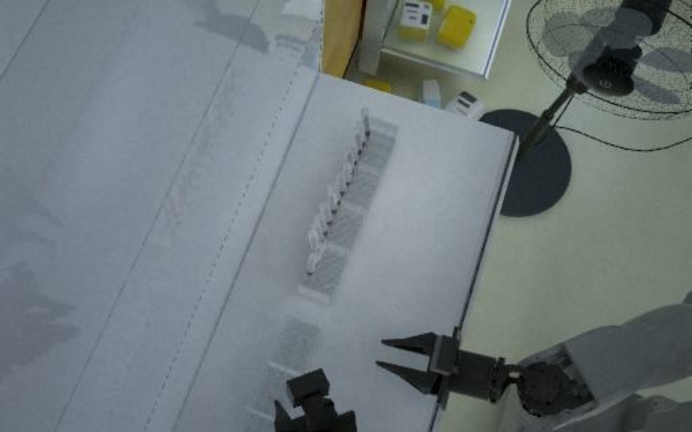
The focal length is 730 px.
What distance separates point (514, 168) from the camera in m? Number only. 2.430
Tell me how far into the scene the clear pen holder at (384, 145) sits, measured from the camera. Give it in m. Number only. 1.213
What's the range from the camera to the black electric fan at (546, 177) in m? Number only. 2.437
